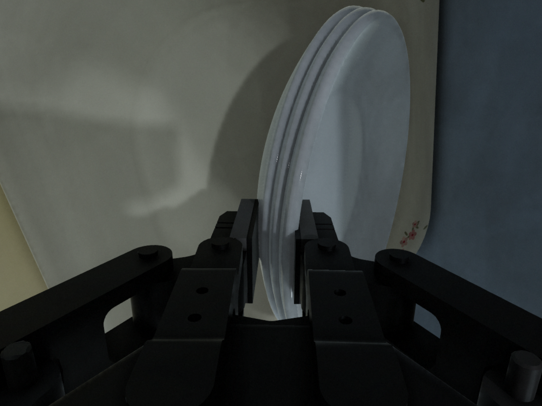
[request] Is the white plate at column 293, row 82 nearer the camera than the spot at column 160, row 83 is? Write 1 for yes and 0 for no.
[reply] 1
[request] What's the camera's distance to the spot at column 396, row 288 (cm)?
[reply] about 10.2cm
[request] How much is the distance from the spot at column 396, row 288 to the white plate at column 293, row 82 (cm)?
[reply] about 7.5cm
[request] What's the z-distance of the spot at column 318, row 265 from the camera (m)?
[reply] about 0.104m
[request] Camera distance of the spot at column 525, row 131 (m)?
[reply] about 0.236m
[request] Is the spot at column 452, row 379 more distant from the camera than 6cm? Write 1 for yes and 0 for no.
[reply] 1
